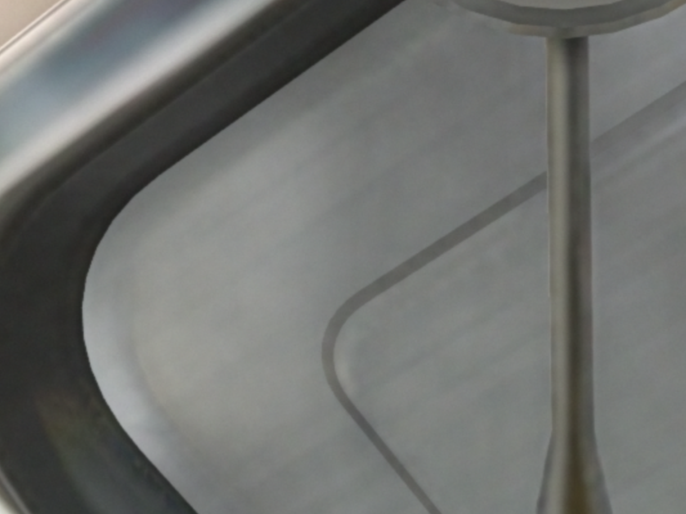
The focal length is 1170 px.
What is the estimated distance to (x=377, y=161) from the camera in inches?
5.12

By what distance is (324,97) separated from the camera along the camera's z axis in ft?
0.42

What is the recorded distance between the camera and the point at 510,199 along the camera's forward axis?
12.8cm

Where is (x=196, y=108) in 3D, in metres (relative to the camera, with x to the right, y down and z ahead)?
(-0.014, -0.014, 0.122)

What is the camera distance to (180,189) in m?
0.14

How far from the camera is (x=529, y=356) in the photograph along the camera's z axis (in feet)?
0.44

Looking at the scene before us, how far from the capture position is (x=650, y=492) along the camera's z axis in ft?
0.45

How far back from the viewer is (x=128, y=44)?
11.3 cm

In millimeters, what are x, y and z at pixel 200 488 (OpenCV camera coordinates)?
(-18, 29, 147)

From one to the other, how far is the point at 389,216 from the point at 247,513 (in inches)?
1.72

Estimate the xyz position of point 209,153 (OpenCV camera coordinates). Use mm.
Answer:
(-14, -11, 132)

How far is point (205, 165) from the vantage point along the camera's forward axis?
0.437 ft

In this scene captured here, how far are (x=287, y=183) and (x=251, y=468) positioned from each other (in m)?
0.04

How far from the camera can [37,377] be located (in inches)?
5.39

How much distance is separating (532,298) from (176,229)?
0.04 meters
